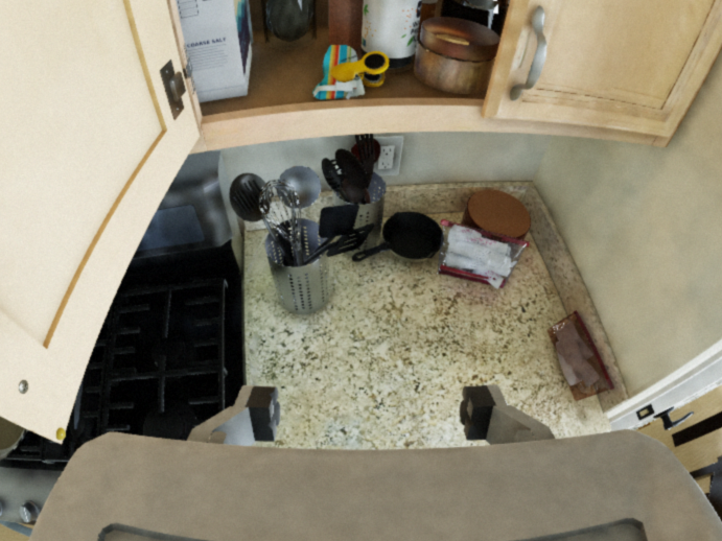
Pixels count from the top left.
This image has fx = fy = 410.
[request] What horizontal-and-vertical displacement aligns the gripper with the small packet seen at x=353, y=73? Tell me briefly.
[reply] 1.3 centimetres left and 18.8 centimetres up in the gripper frame.
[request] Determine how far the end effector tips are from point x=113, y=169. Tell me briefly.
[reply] Around 28.4 centimetres to point x=113, y=169.
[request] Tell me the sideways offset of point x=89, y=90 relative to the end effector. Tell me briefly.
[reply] 20.6 centimetres left, more or less.
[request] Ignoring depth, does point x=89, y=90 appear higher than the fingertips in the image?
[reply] Yes.
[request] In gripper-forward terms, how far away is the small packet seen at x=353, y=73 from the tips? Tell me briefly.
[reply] Roughly 37.4 centimetres ahead of the tips.
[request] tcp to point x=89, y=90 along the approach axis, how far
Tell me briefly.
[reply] Point x=89, y=90: 13.1 centimetres.
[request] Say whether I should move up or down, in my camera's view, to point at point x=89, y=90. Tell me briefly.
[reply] Looks like up.
